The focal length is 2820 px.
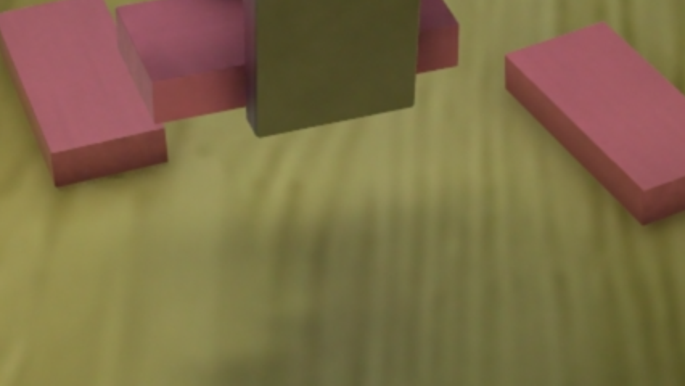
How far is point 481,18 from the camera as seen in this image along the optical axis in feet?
1.68

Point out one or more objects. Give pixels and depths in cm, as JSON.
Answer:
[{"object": "pink block", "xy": [94, 132], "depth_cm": 47.5}]

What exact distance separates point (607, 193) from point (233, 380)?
0.245 feet

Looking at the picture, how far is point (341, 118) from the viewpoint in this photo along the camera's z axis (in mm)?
393

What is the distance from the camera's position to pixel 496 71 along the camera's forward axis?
19.56 inches

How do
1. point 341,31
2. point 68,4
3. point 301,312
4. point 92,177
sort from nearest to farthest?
point 341,31
point 301,312
point 92,177
point 68,4

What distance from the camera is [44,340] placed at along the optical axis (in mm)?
444

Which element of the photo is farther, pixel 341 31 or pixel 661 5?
pixel 661 5

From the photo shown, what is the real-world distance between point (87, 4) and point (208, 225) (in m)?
0.06

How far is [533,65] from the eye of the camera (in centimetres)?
48.5

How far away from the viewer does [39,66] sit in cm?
49.2

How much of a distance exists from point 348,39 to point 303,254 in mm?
81

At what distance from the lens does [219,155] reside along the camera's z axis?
1.579 ft

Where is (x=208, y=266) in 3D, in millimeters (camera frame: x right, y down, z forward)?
(-22, 12, 457)

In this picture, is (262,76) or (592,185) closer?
(262,76)

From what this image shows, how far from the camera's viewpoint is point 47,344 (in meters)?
0.44

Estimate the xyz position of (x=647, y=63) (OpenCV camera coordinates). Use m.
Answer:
(0.052, -0.022, 0.483)

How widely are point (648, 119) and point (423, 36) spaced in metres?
0.08
